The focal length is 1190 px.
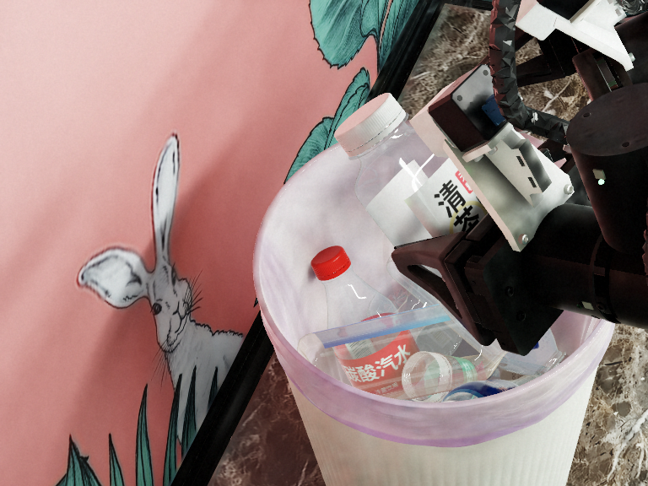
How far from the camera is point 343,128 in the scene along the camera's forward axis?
67.9 cm

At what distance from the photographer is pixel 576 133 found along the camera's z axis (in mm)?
544

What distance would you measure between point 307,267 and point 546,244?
35.3 cm

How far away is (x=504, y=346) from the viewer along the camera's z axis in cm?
64.2

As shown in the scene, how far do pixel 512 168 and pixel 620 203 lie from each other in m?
0.087

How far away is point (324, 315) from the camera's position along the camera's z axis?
99.6 centimetres

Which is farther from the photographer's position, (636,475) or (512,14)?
(636,475)

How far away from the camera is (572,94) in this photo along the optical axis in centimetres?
133.9

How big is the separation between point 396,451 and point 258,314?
416 millimetres

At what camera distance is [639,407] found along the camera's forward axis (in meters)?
1.080

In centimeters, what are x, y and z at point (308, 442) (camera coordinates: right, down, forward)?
(-1.4, 18.3, 109.1)

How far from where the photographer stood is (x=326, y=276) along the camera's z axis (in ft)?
3.065

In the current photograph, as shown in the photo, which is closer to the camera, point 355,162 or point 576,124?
point 576,124

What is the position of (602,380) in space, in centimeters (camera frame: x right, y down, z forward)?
(25.8, 12.8, 110.1)

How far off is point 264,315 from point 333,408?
0.261 ft

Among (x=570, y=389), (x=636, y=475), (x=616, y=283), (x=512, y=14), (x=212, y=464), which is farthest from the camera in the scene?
(x=212, y=464)

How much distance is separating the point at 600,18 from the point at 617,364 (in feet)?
1.472

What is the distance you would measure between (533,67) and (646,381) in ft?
1.238

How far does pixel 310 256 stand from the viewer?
3.093ft

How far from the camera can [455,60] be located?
4.568 feet

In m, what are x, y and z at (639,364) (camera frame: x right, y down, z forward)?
(0.295, 0.114, 1.108)

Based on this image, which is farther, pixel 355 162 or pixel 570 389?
pixel 355 162

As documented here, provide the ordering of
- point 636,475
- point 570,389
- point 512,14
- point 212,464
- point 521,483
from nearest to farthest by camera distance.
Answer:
point 512,14 < point 570,389 < point 521,483 < point 636,475 < point 212,464
